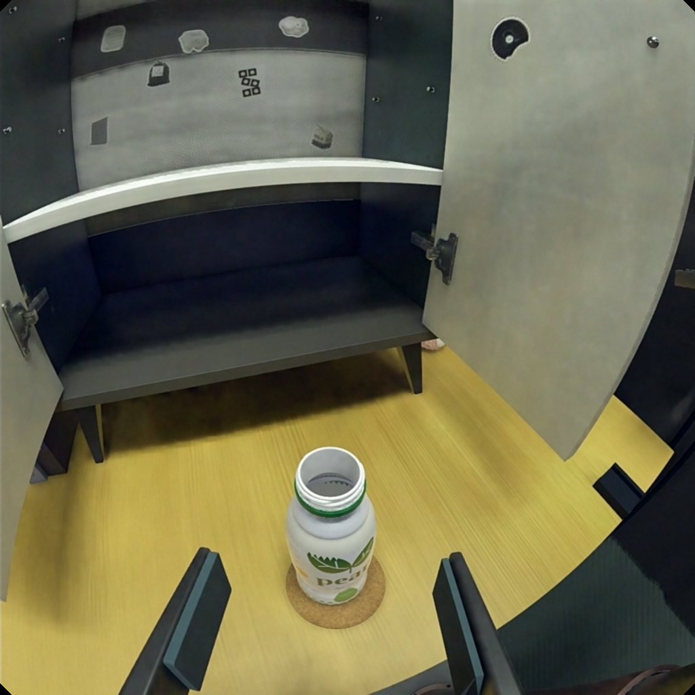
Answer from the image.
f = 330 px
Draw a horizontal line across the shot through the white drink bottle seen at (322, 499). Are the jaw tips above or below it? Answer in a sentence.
In the shot, the jaw tips are below the white drink bottle seen at (322, 499).
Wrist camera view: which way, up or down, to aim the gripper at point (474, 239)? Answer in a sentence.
Aiming the end effector at point (474, 239) requires, in the camera image, a move up.
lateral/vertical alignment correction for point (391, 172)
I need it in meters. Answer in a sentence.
To line the gripper up with point (391, 172), it should move 0.051 m to the right and 0.199 m up.
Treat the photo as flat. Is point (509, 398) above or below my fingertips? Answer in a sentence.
In the photo, point (509, 398) is above the fingertips.
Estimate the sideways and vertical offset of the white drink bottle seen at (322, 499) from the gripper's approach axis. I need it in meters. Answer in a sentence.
To line the gripper up with the white drink bottle seen at (322, 499) in its own frame, it should move 0.007 m to the left and 0.017 m down.
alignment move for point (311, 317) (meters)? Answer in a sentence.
Along its own axes, the gripper should go toward point (311, 317) by 0.042 m to the left and 0.030 m up.
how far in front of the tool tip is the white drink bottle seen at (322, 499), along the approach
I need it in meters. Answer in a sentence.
Counting only the direction the gripper points, the white drink bottle seen at (322, 499) is ahead of the jaw tips by 0.065 m.
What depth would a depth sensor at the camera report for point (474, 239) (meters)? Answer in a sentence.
The distance from the camera to point (474, 239) is 0.314 m.
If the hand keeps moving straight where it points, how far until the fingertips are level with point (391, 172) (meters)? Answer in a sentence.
The forward offset of point (391, 172) from the gripper's fingertips along the gripper's axis is 0.276 m.
